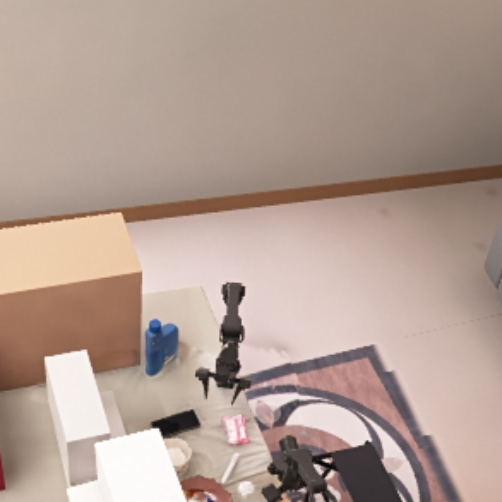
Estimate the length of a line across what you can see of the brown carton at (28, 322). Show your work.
True size: about 56.3 cm
Opposite edges: (15, 227), (38, 385)
Apparent size = sqrt((38 - 15)^2 + (385 - 227)^2) = 160 px
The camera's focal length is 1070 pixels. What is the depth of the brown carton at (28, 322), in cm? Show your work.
Depth = focal length * true size / apparent size = 1070 * 56.3 / 160 = 376.5 cm
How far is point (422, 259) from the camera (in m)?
5.181
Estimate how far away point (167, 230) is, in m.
5.103
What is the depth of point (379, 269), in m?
5.094
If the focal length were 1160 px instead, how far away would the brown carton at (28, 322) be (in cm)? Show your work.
Depth = focal length * true size / apparent size = 1160 * 56.3 / 160 = 408.2 cm
